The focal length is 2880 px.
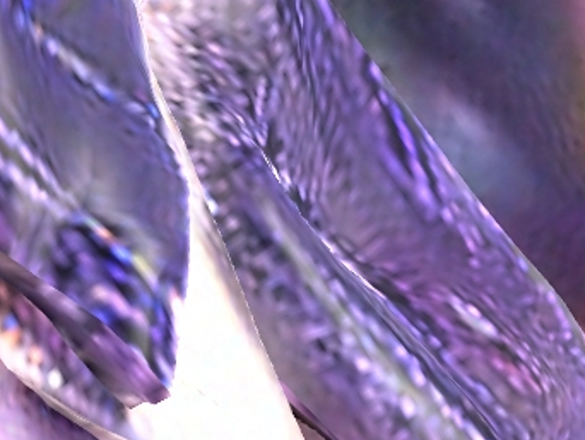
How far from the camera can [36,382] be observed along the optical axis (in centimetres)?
58.9

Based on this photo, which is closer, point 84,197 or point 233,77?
point 84,197

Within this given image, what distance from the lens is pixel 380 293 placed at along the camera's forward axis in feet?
2.682

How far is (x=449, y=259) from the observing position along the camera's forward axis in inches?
34.82

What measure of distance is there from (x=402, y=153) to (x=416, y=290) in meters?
0.072

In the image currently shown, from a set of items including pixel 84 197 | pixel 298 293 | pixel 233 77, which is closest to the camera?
pixel 84 197

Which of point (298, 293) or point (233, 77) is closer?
point (298, 293)

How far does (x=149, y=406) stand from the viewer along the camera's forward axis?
2.053 ft

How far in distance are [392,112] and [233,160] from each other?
0.570 ft

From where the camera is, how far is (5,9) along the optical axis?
0.565 m

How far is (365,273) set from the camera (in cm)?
83.3

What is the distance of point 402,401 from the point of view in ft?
2.493

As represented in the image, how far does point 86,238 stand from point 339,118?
0.318 meters

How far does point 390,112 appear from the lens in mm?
918

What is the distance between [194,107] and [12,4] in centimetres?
20.4

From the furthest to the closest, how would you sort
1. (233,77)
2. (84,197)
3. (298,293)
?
(233,77)
(298,293)
(84,197)

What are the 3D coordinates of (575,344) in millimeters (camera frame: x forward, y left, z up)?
(951, -94, -41)

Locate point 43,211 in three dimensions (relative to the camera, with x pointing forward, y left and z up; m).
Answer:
(0.558, 0.048, 0.002)

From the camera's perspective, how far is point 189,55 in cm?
80.9

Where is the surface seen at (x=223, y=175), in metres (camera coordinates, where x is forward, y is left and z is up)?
(0.748, 0.018, 0.012)

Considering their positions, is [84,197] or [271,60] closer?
[84,197]

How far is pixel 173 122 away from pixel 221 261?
5.5 cm

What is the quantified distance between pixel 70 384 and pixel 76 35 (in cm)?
7.2
